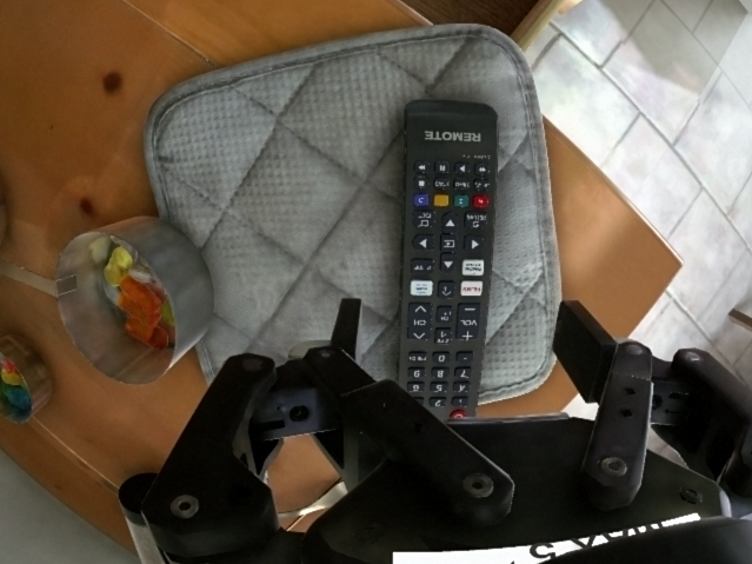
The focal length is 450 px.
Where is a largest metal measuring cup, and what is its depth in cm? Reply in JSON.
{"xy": [191, 270], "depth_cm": 21.3}
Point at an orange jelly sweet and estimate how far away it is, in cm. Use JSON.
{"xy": [147, 304], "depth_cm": 23.4}
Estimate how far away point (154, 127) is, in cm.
21.2
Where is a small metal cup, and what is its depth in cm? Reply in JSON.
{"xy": [25, 353], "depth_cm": 24.4}
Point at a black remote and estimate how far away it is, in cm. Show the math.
Position in the image: (439, 375)
Edge pixels: (400, 258), (492, 261)
Span in the image = √((492 - 400)² + (261 - 258)²) = 92 px
True span ≈ 4.4 cm
Depth = focal length × true span / span in the image = 450 × 4.4 / 92 = 21.5 cm
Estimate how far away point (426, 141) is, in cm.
19.6
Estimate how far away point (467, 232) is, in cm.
20.4
